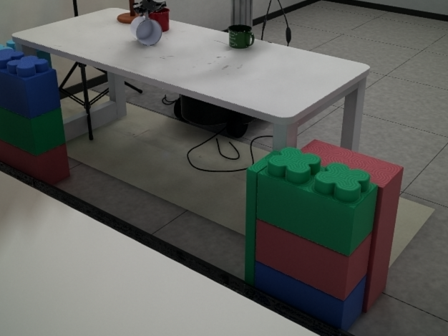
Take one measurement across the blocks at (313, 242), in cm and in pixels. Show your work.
Physical size ≈ 50.9 cm
Endpoints: (303, 310), (329, 143)
Apparent size = sqrt((329 - 303)^2 + (310 - 143)^2) = 169 px
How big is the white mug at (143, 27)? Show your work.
Physical size ≈ 13.2 cm
Endpoints: (135, 18), (157, 42)
Apparent size = sqrt((157 - 135)^2 + (42 - 18)^2) = 33 px
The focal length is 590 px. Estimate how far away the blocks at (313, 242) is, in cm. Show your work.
Distance from the camera = focal length * physical size / apparent size = 590 * 50.9 / 169 = 177.7 cm
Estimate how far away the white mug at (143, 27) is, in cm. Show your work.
Distance from the camera = focal length * physical size / apparent size = 590 * 13.2 / 33 = 236.0 cm
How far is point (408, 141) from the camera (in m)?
2.886
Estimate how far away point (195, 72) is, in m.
2.096
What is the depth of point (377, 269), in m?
1.792
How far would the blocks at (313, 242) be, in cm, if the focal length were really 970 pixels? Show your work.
Distance from the camera = focal length * physical size / apparent size = 970 * 50.9 / 169 = 292.1 cm
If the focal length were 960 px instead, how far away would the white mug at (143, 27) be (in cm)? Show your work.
Distance from the camera = focal length * physical size / apparent size = 960 * 13.2 / 33 = 384.0 cm
